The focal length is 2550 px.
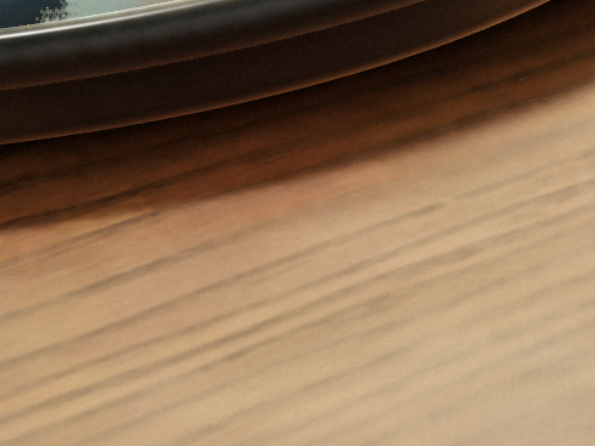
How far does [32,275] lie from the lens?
38.3 centimetres

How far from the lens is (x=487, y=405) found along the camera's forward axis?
341 millimetres

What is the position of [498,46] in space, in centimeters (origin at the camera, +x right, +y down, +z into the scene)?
(3.5, -3.1, 44.9)

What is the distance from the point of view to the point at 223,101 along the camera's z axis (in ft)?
1.41

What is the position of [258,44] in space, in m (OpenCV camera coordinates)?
(-0.006, -0.029, 0.411)

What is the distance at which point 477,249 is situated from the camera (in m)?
0.38

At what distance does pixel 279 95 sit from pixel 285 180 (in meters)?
0.03

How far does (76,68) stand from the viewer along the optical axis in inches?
15.85

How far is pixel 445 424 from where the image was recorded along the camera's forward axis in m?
0.34

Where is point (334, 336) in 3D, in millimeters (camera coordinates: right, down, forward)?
(5, 16, 361)

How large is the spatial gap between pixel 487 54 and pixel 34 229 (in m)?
0.09

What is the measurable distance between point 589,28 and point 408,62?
0.113 ft

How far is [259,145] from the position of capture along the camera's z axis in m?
0.42

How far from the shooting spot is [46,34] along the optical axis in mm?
401

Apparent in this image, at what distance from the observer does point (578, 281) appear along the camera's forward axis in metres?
0.37
